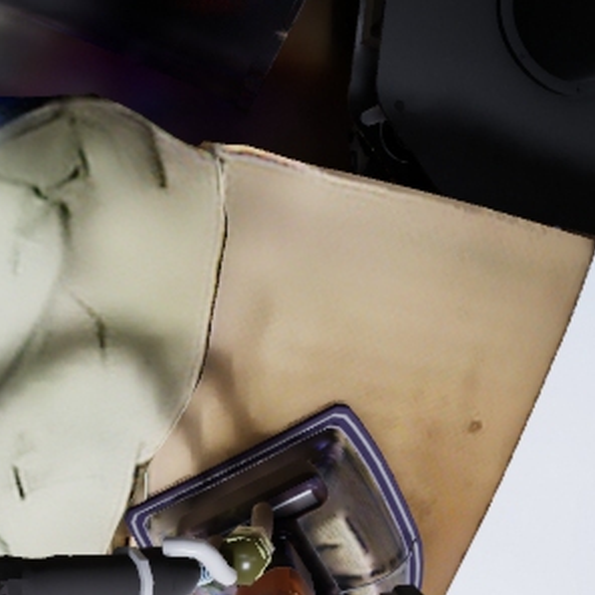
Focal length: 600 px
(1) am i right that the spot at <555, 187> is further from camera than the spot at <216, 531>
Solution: Yes
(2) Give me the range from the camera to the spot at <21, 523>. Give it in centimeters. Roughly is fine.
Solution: Looks like 28 centimeters.
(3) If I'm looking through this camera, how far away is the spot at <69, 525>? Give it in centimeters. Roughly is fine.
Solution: 28 centimeters or so.
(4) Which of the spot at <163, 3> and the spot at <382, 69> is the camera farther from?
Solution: The spot at <382, 69>, it's more distant.
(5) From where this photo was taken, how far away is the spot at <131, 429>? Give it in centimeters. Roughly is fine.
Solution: 28 centimeters, roughly.
